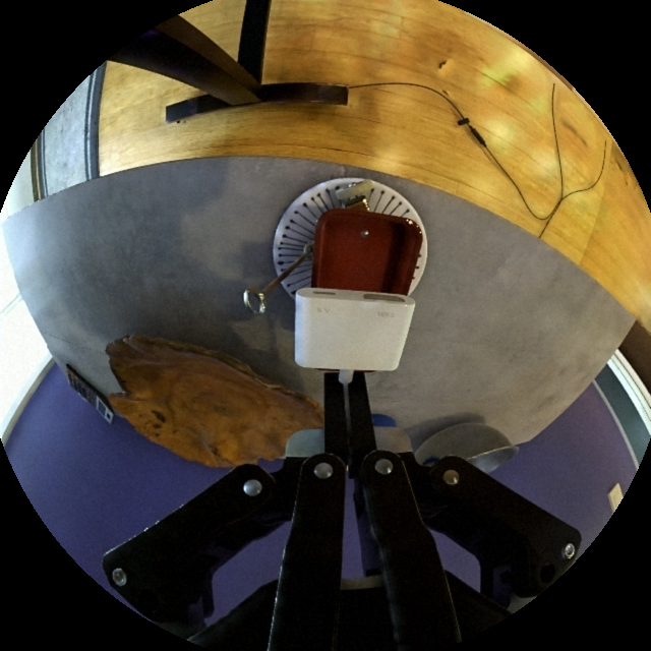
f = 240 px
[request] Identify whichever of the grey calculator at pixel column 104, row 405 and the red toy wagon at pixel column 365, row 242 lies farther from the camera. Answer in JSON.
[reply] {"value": "grey calculator"}
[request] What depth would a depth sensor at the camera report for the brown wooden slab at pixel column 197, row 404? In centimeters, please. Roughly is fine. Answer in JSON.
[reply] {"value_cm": 26}
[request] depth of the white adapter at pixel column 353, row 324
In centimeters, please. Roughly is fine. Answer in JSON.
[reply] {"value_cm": 7}
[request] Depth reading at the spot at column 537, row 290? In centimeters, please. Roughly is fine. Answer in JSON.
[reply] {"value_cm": 16}
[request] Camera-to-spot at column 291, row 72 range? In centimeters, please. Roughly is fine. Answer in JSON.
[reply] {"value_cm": 48}
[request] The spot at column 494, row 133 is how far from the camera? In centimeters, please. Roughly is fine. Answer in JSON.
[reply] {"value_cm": 56}
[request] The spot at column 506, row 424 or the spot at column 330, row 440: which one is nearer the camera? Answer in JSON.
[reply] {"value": "spot at column 330, row 440"}
